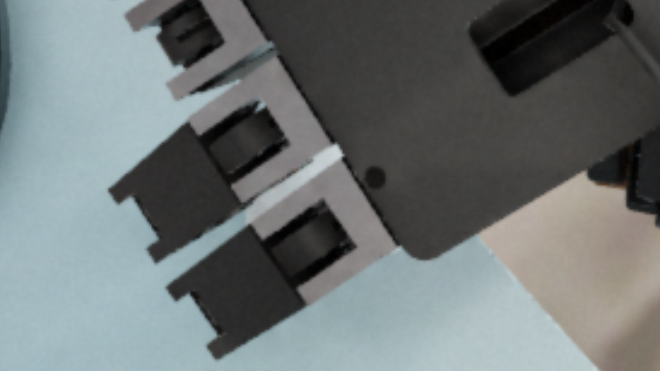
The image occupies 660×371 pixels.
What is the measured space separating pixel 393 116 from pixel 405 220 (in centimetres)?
2.5

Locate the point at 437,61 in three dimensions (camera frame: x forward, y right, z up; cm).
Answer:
(35.0, 2.5, 2.9)

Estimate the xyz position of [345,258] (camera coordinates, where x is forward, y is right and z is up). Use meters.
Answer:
(0.366, 0.004, -0.017)

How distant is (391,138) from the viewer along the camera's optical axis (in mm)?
358

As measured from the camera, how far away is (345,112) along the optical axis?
1.182 feet

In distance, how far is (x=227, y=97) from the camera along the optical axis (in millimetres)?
367

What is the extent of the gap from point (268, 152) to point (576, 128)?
0.252 feet

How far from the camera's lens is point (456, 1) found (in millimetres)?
346

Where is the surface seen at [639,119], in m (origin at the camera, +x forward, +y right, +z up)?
(0.338, 0.069, 0.015)

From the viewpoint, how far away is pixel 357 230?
0.364 m

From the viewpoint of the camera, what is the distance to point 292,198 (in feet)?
1.206

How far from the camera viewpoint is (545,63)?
34.9 centimetres

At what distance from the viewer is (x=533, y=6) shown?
351mm

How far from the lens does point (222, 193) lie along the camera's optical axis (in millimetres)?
384
